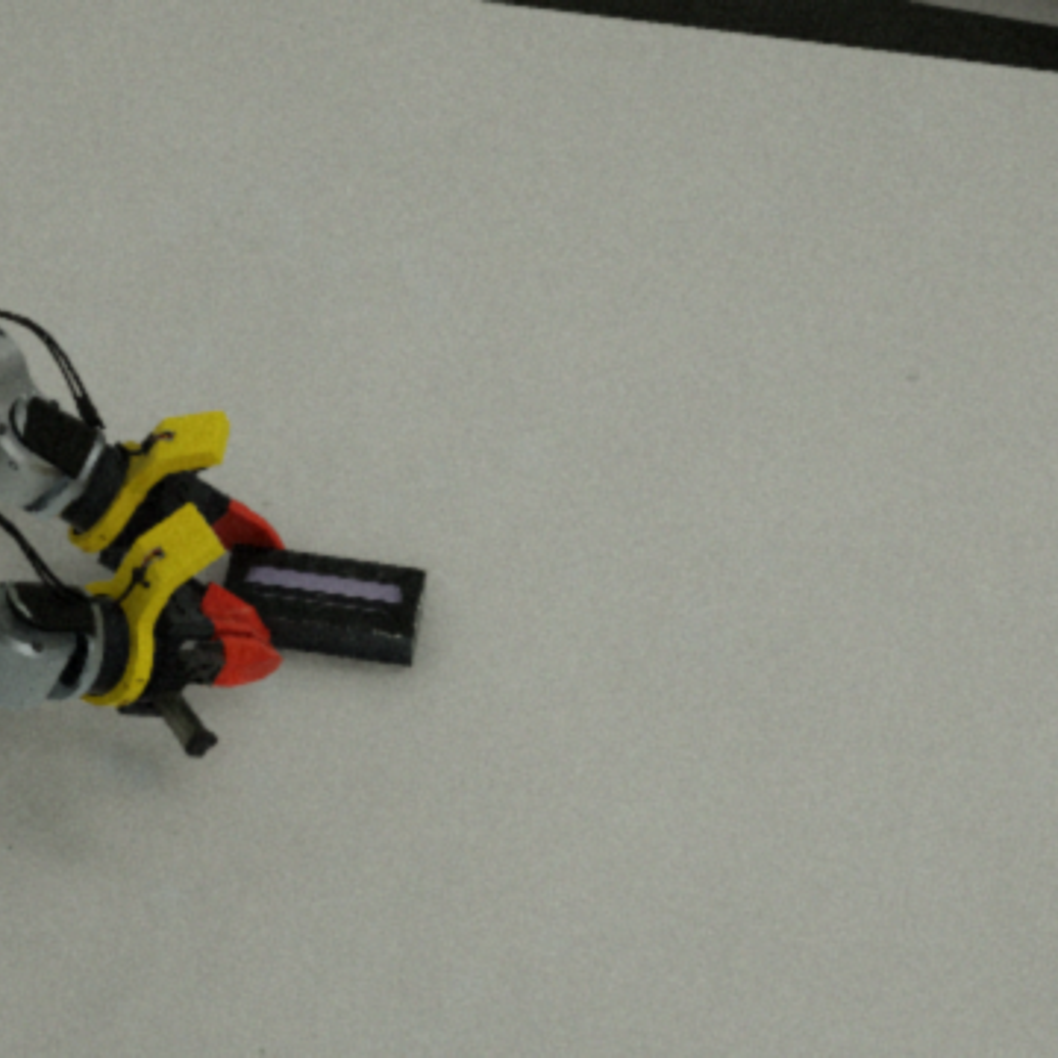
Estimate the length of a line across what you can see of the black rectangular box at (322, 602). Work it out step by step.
Actual size: about 5.8 cm
Edges: (315, 651), (329, 555)
Apparent size = sqrt((329 - 315)^2 + (651 - 555)^2) = 97 px
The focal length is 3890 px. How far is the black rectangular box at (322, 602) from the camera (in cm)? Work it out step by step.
Depth = focal length * actual size / apparent size = 3890 * 5.8 / 97 = 232.6 cm
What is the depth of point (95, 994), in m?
2.04
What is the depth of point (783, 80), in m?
2.55
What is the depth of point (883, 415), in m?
2.34
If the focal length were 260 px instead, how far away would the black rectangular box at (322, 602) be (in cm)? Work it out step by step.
Depth = focal length * actual size / apparent size = 260 * 5.8 / 97 = 15.5 cm
